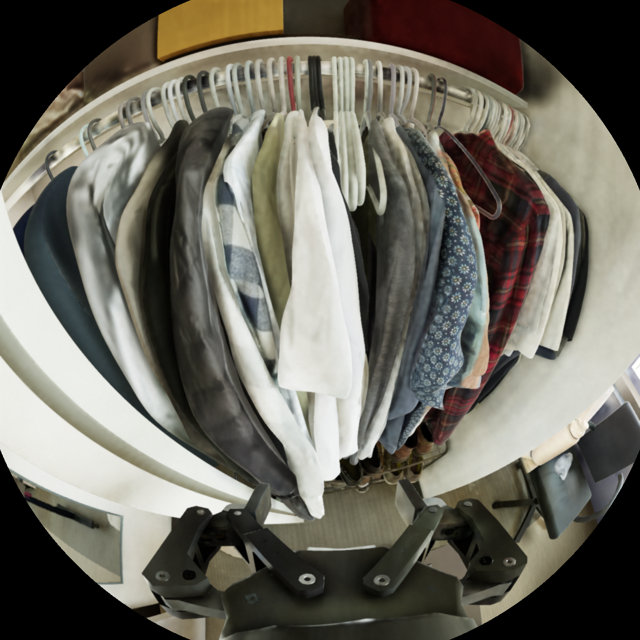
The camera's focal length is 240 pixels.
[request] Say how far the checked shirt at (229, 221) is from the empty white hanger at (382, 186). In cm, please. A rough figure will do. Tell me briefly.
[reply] Just about 16 centimeters.
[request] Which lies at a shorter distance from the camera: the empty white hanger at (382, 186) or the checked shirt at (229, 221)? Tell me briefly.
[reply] Looks like the checked shirt.
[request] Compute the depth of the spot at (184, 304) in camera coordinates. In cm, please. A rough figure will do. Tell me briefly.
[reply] About 17 centimeters.
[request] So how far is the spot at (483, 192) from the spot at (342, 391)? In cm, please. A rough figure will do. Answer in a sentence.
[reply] I get 39 centimeters.
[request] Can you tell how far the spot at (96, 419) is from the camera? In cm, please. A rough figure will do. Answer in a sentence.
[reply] It's about 11 centimeters away.
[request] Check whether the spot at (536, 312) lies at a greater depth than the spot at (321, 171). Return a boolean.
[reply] true
